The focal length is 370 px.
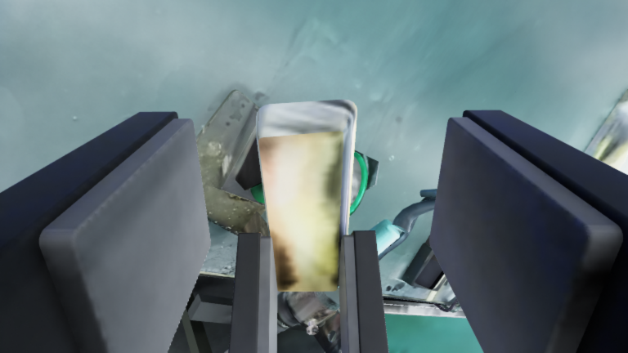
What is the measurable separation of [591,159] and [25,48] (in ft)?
1.103

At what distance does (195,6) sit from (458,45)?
1.042 ft

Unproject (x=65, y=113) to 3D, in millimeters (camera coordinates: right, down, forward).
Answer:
(-195, -50, 290)

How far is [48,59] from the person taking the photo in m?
0.272

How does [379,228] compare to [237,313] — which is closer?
[237,313]

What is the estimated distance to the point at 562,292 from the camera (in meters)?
0.035

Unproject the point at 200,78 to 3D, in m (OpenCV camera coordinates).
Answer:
(-0.101, -0.088, 0.328)

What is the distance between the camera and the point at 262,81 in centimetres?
35.6

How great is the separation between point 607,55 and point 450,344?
61.0cm

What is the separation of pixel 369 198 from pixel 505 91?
260 mm

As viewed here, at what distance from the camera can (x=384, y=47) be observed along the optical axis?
40.8cm

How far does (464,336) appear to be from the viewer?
2.564ft

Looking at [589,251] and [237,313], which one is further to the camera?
[237,313]

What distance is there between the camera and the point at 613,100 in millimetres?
700

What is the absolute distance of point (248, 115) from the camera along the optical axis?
0.357 m

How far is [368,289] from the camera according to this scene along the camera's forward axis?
4.16 inches

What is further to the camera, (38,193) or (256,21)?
(256,21)
